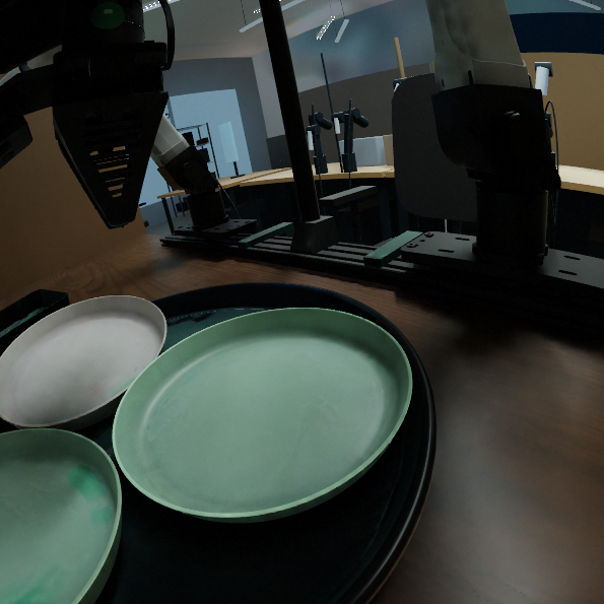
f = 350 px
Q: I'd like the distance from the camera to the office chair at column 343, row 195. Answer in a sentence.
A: From where the picture was taken, the office chair at column 343, row 195 is about 46.3 inches away.
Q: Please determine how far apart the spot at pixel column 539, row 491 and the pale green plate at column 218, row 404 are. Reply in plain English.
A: Straight-line distance, the spot at pixel column 539, row 491 to the pale green plate at column 218, row 404: 7.6 inches.
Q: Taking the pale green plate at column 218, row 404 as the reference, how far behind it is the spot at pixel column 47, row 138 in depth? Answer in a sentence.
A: The distance from the camera to the spot at pixel column 47, row 138 exceeds that to the pale green plate at column 218, row 404 by 20.4 inches.
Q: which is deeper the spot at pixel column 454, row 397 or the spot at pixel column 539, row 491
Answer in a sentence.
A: Comparing how far the spot at pixel column 454, row 397 and the spot at pixel column 539, row 491 are from the camera, the farther is the spot at pixel column 454, row 397.
